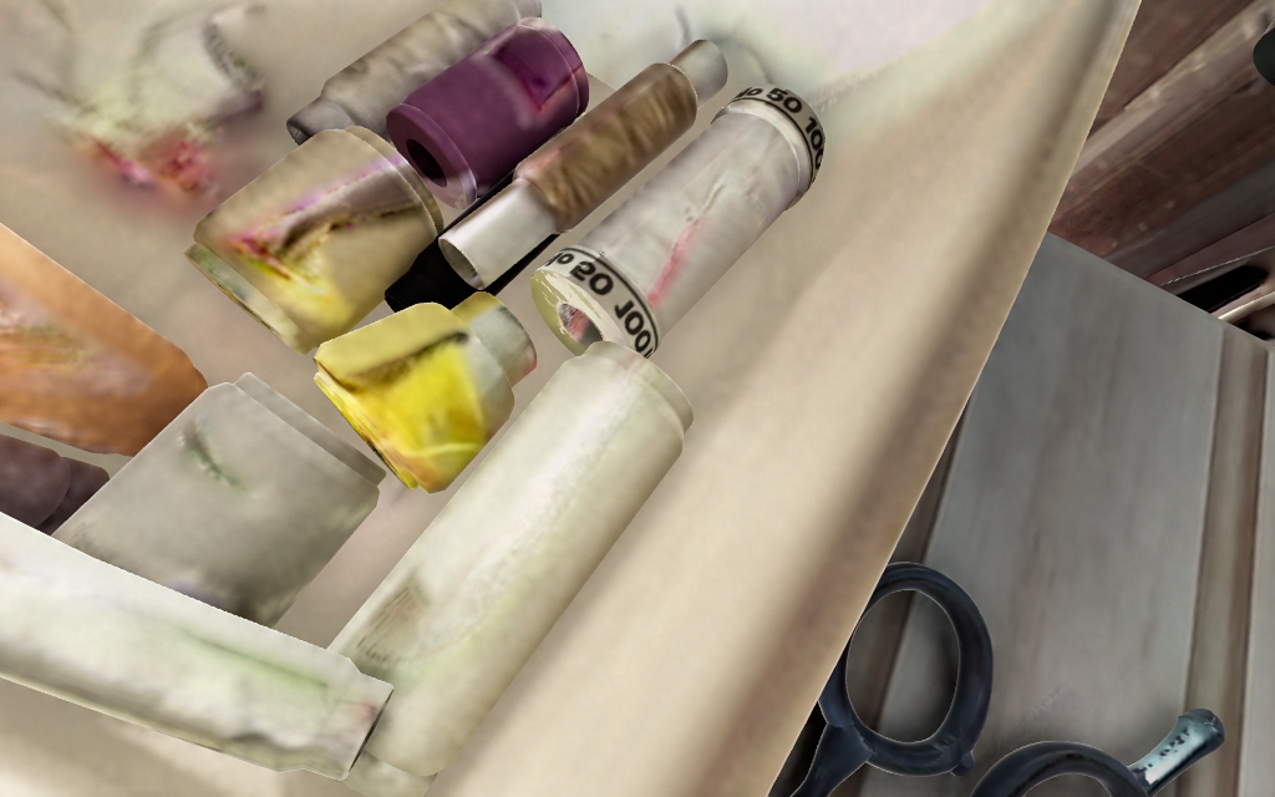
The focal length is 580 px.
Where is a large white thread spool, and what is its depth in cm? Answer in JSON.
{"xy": [772, 166], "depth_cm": 8.6}
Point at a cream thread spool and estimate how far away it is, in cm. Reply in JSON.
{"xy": [462, 592], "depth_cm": 6.1}
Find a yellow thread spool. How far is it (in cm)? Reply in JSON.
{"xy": [421, 367], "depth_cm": 6.6}
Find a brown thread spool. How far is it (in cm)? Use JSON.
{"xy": [589, 167], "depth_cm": 7.9}
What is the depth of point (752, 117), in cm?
8.8
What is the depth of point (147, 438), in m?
0.072
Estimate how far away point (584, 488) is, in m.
0.067
